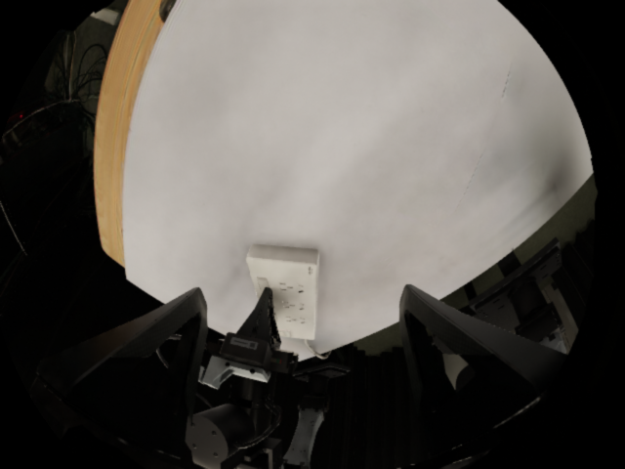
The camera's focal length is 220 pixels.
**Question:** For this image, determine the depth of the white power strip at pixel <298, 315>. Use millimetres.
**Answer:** 332 millimetres

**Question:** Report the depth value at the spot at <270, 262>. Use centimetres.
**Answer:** 25.9 centimetres

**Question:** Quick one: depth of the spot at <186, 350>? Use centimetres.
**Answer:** 7.9 centimetres

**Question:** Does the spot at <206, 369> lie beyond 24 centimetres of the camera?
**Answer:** No

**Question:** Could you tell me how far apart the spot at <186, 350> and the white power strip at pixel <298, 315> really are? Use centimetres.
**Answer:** 26.6 centimetres

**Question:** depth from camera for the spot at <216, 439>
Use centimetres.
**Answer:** 13.1 centimetres

